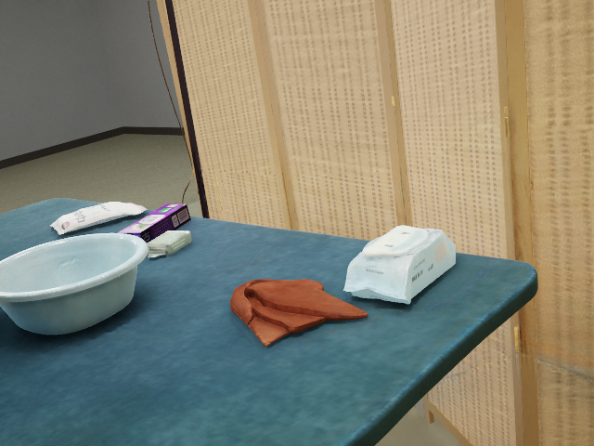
Prompt: Estimate depth: the light blue basin at pixel (101, 290).
A) 0.5 ft B) 1.0 ft C) 3.5 ft D) 1.9 ft
Response: C) 3.5 ft

Prompt: Estimate depth: the small pale green packet at pixel (175, 237).
A) 2.4 ft B) 4.5 ft
Response: B) 4.5 ft

Prompt: Estimate depth: the white soft package at pixel (107, 212).
A) 5.3 ft B) 3.0 ft
Response: A) 5.3 ft

Prompt: Estimate depth: the wet wipes pack at pixel (386, 276).
A) 32.8 ft B) 3.3 ft C) 15.3 ft D) 7.1 ft
Response: B) 3.3 ft

